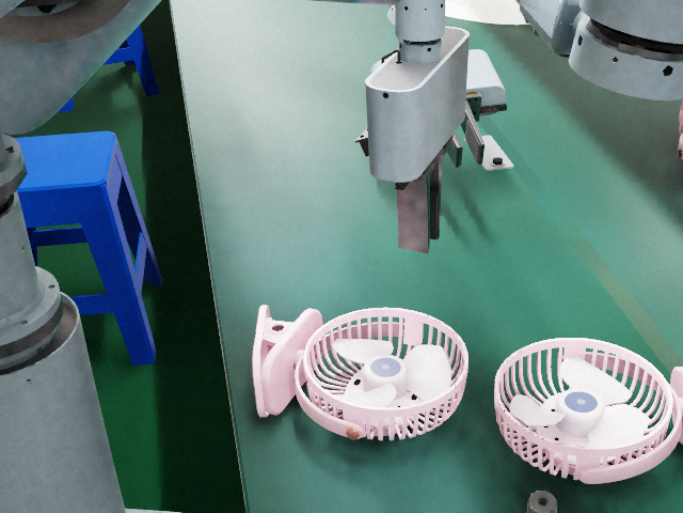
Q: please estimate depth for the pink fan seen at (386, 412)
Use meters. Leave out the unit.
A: 0.89
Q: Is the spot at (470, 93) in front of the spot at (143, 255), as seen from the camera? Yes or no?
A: yes
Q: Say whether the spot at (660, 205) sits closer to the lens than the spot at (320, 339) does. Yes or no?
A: no
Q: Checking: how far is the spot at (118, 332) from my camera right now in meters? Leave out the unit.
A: 2.44
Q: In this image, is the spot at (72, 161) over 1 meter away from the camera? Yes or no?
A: yes
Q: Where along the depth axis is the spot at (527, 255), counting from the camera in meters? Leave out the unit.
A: 1.23
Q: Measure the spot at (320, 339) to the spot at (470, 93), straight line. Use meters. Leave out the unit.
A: 0.41
